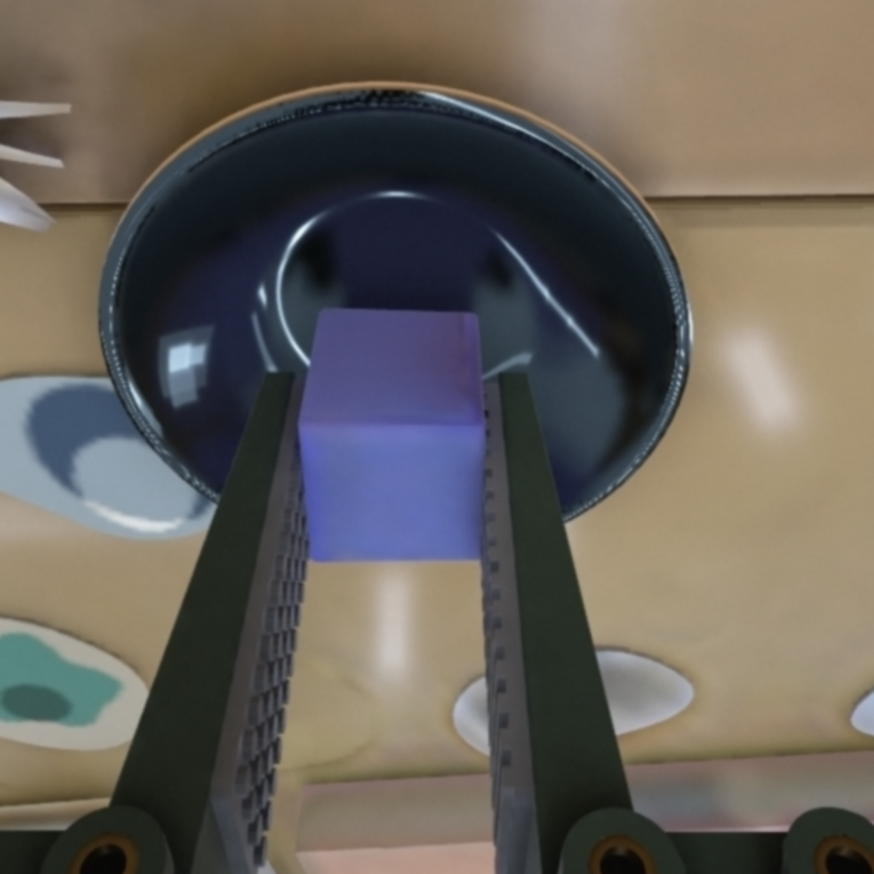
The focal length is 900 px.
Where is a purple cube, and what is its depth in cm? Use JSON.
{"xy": [371, 384], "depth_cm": 13.5}
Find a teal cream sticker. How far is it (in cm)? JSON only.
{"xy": [41, 694], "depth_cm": 25.6}
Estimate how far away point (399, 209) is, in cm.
15.9
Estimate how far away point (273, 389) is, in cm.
14.1
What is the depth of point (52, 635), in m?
0.239
